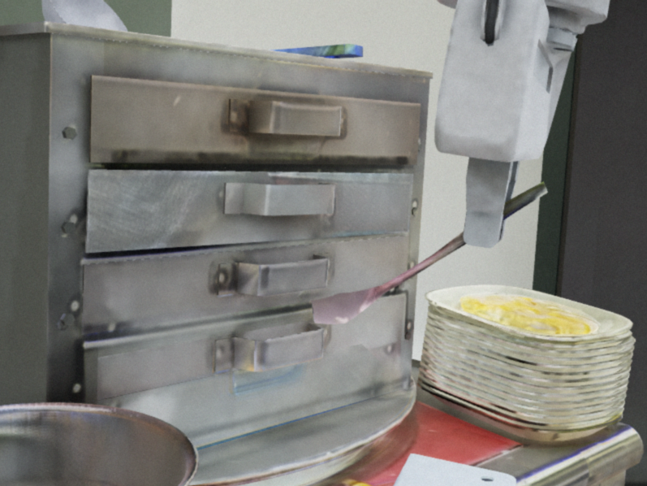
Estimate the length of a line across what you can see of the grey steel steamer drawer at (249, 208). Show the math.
Actual span ≈ 5.1 cm
Endpoints: (249, 171), (249, 241)
Apparent span = 241 - 171 = 70 px
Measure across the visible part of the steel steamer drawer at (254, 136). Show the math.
Actual span ≈ 5.2 cm
Endpoints: (254, 163), (255, 89)
Apparent span = √((255 - 254)² + (163 - 89)²) = 74 px
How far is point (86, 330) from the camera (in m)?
0.57
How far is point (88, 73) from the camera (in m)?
0.55
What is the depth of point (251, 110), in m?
0.63
